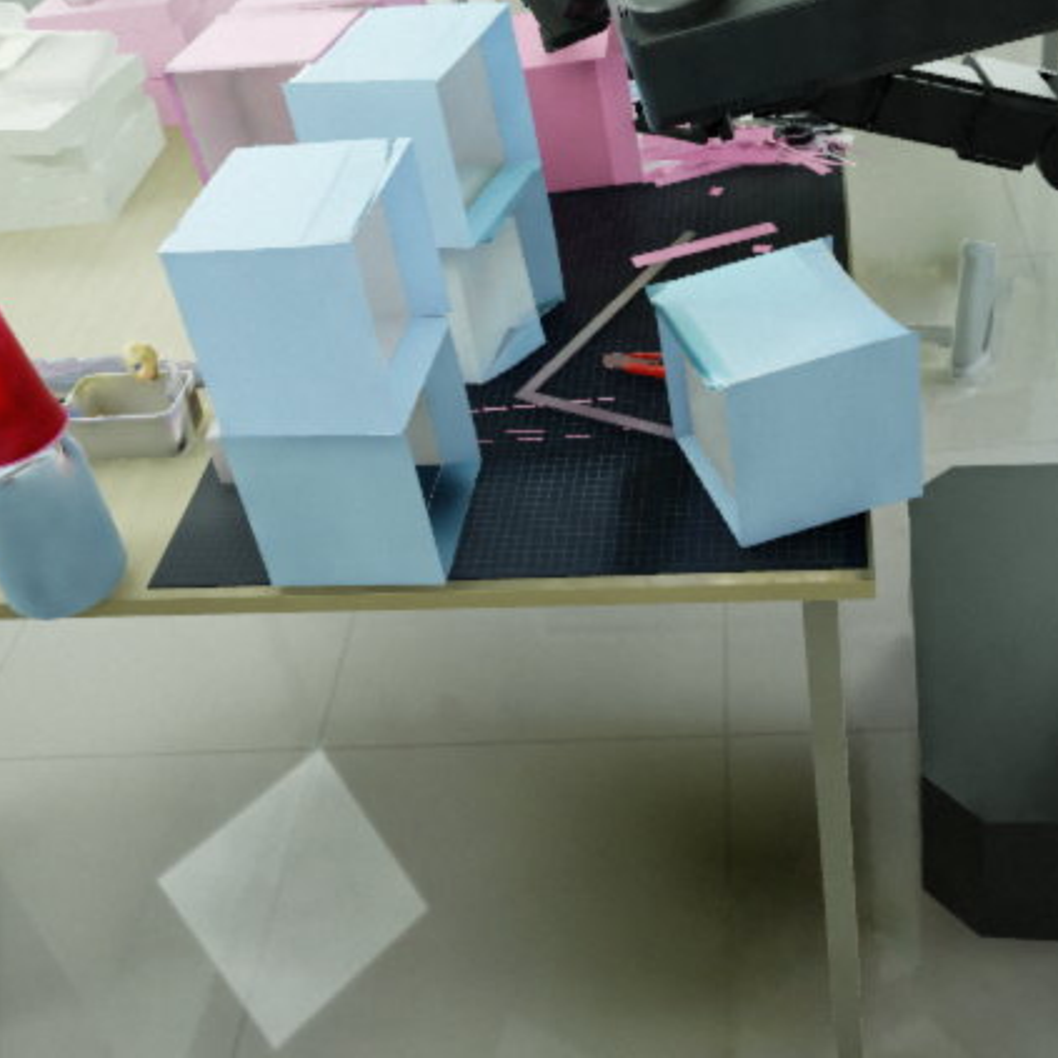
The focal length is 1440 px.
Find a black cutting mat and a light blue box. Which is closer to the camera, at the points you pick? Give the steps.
Black cutting mat: pixel (521, 488), depth ≈ 123.5 cm
Light blue box: pixel (829, 401), depth ≈ 106.0 cm
Comparison: 106.0 < 123.5
Answer: light blue box
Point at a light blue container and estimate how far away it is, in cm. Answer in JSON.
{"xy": [23, 526], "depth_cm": 114.5}
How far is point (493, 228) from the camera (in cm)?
128.6
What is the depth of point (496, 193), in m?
1.33
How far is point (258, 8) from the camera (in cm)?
138.6
